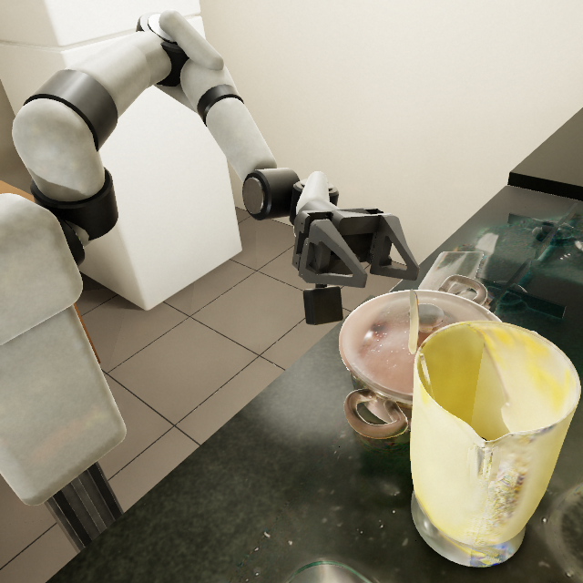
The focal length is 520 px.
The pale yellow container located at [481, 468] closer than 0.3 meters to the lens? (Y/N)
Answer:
N
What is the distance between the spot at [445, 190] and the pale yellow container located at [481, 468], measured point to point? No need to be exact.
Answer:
The distance separating the spot at [445, 190] and the pale yellow container located at [481, 468] is roughly 1.9 meters.
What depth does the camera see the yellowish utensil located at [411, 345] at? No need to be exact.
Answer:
The yellowish utensil located at [411, 345] has a depth from the camera of 0.5 meters.
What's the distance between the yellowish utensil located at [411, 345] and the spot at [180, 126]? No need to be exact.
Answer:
The actual distance between the yellowish utensil located at [411, 345] and the spot at [180, 126] is close to 2.0 meters.
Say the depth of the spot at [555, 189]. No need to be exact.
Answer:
The range from the camera to the spot at [555, 189] is 1.2 meters.
